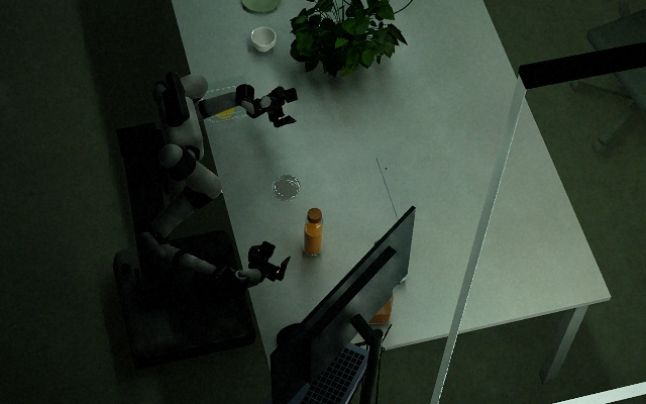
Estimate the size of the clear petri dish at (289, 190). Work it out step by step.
Actual span ≈ 10.3 cm
Opposite edges: (271, 188), (300, 188)
Span in the image = 300 − 271 = 29 px
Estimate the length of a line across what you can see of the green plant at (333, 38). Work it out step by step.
Actual span ≈ 40.4 cm
Opposite edges: (295, 38), (404, 38)
Span in the image = 404 − 295 = 109 px
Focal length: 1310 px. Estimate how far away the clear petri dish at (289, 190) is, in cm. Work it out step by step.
Distance = focal length × actual span ÷ span in the image = 1310 × 10.3 ÷ 29 = 465.3 cm
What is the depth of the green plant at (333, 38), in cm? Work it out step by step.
Distance = focal length × actual span ÷ span in the image = 1310 × 40.4 ÷ 109 = 485.5 cm
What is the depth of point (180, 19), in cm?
511.8
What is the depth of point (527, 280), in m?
4.55
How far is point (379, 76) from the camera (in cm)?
500.7
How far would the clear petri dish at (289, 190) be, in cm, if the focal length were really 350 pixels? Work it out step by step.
Distance = focal length × actual span ÷ span in the image = 350 × 10.3 ÷ 29 = 124.3 cm
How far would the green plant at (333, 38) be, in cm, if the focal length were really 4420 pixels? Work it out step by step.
Distance = focal length × actual span ÷ span in the image = 4420 × 40.4 ÷ 109 = 1638.2 cm
